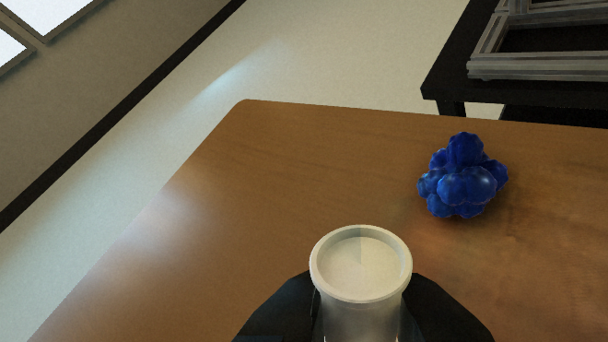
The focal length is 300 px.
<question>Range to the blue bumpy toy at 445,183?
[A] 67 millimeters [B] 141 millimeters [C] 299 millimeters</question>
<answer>[B] 141 millimeters</answer>
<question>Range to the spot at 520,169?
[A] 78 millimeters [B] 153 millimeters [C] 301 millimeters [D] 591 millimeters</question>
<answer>[B] 153 millimeters</answer>
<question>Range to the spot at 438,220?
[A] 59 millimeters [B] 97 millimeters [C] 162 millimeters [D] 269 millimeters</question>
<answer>[C] 162 millimeters</answer>
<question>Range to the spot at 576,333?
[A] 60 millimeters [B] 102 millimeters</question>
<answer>[B] 102 millimeters</answer>
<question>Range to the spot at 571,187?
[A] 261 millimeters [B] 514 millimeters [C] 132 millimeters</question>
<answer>[C] 132 millimeters</answer>
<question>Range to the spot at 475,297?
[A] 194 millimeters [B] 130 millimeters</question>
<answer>[B] 130 millimeters</answer>
